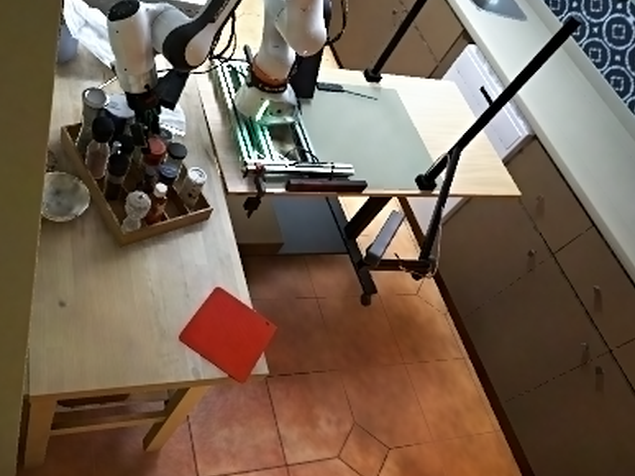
Give me the range from the camera to point (475,232).
Answer: 2.83 m
How far away does the red mat at (240,340) sit from the point where this was shot?
Answer: 1.32 m
dist the red mat at (240,340) to point (414,421)?
Answer: 1.47 m
Point (475,232) from point (286,245), distance?
Answer: 0.91 m
point (422,114) vs point (286,245), which is further away
Answer: point (286,245)
